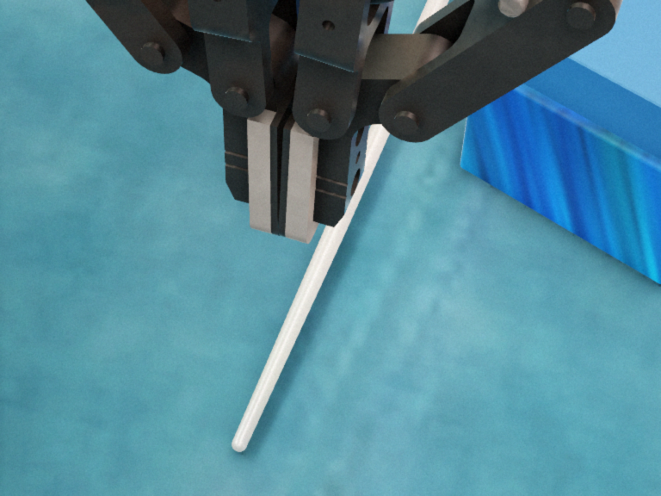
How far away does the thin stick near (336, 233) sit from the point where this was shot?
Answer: 420 mm.
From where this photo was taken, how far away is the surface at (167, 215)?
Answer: 429 mm.
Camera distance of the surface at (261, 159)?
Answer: 345 mm.
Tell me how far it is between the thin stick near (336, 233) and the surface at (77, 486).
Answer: 94 mm.
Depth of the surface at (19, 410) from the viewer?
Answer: 389 mm.
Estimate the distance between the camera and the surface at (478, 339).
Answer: 407 mm.
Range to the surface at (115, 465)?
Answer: 380 mm.
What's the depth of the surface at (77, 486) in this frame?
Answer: 376 mm.
